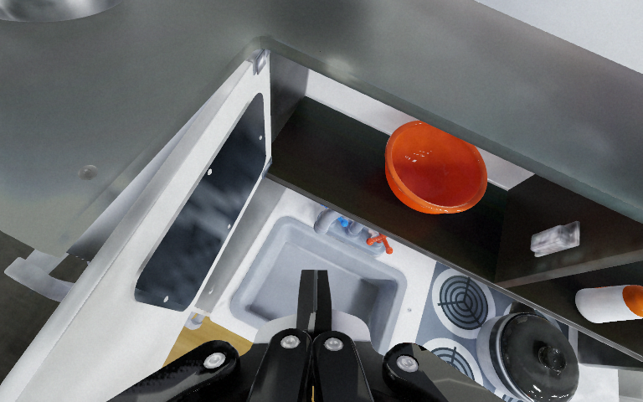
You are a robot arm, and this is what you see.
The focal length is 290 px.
Q1. Determine the axial distance between the fingertips and the faucet at pixel (327, 217).
A1. 9.4 in

Q2. Check: the faucet at pixel (327, 217) lies to the left of the end effector?
A2. no

Q3. Whether the orange bowl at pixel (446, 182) is to the gripper's right.
A3. yes

Q4. What distance lies between the white shaker and the tips of the gripper?
A4. 12.7 in

Q5. How much more must the gripper move forward for its fingers to be level with the orange bowl?
A5. 8.6 in

Q6. What's the move from fingertips to the point at (195, 296), per gripper axis?
A6. left: 4.1 in, down: 2.9 in, forward: 4.1 in

Q7. What is the forward (approach-axis) distance from the jaw tips to the point at (280, 235)?
A7. 14.6 in

Q8. Determine whether the point at (412, 144) is within 20 in of the end-effector fingertips.
A8. yes

